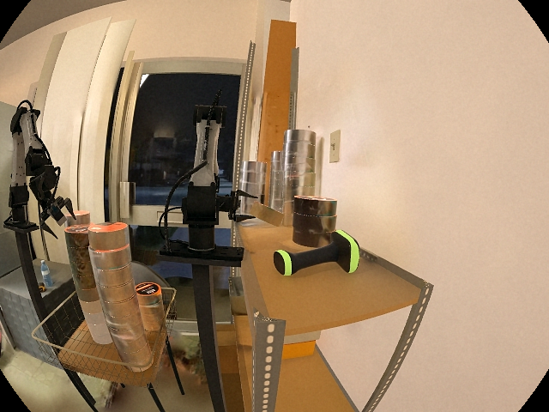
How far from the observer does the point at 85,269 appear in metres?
0.531

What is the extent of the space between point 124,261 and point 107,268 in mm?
56

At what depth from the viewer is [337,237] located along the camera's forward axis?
472mm

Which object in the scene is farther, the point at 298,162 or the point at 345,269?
the point at 298,162

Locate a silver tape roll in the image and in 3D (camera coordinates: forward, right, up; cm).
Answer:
(98, 233), at (44.8, -46.6, -7.1)

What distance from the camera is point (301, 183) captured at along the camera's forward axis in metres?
0.804

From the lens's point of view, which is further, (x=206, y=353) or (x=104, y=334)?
(x=104, y=334)

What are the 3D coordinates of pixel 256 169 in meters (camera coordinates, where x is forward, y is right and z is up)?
(1.003, -0.081, 0.168)

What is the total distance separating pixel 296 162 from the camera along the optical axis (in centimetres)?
80.0

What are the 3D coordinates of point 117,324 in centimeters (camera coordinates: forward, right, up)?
(46.7, -46.7, -35.2)

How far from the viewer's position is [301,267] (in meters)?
0.412

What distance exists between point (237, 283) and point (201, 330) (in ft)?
2.254

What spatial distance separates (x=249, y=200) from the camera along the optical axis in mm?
1023

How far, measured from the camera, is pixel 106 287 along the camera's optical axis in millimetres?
453

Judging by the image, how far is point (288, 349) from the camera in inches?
27.68

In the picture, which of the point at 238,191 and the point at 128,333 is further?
the point at 238,191

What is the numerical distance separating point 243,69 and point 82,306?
1.649 metres

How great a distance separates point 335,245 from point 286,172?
438 mm
